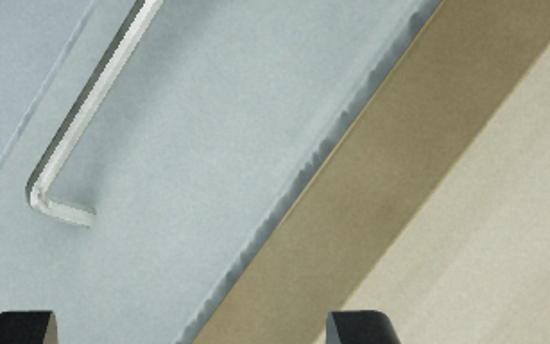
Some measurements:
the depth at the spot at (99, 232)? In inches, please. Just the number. 13.2
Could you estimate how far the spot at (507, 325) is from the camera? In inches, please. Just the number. 11.5
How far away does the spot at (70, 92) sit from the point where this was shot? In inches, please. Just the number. 14.6
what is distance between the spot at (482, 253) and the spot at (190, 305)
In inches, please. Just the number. 3.4
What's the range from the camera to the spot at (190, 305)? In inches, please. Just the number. 11.5
